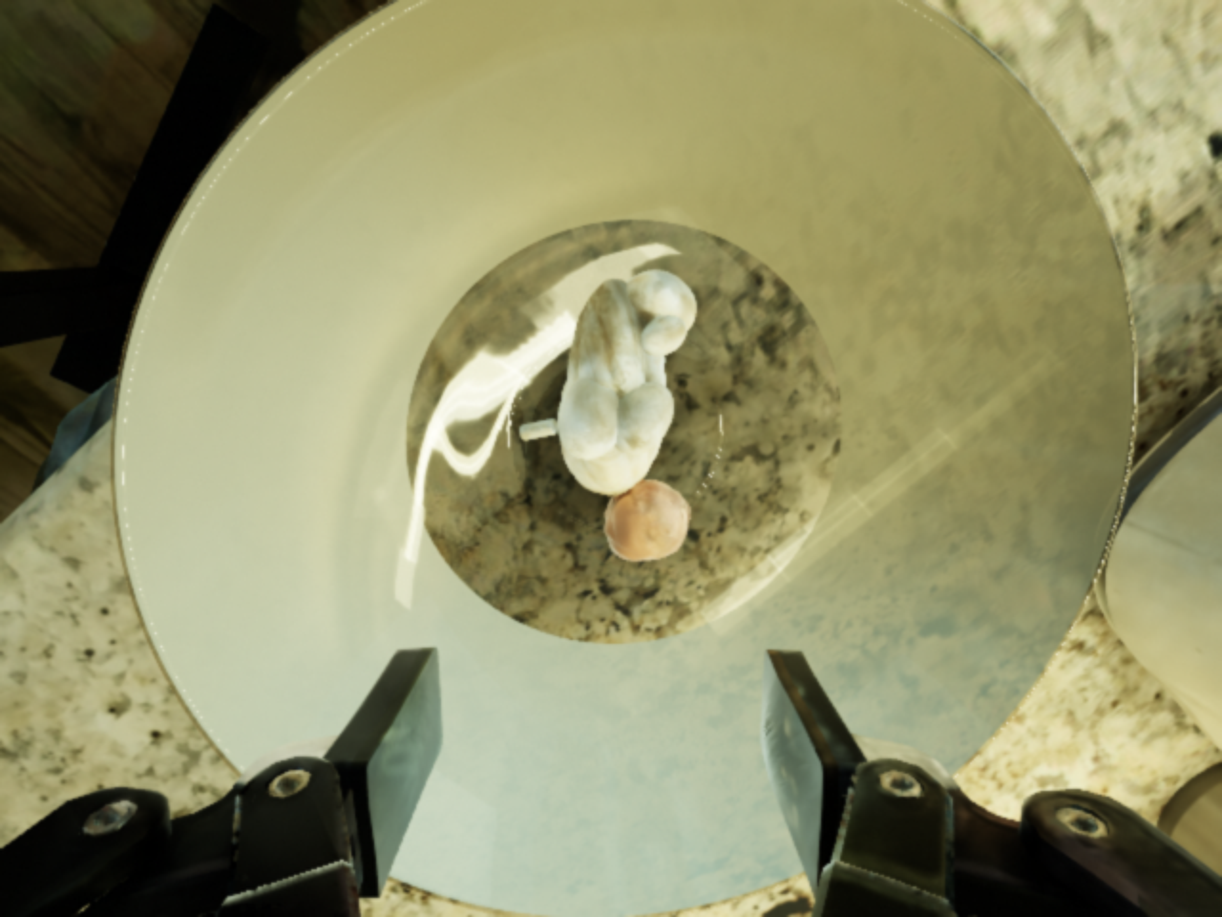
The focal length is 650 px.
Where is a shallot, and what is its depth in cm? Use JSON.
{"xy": [655, 524], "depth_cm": 24.9}
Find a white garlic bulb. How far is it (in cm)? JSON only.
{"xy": [627, 426], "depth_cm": 22.6}
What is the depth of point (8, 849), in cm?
7.0
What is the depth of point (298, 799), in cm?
7.8
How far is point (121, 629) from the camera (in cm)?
27.9
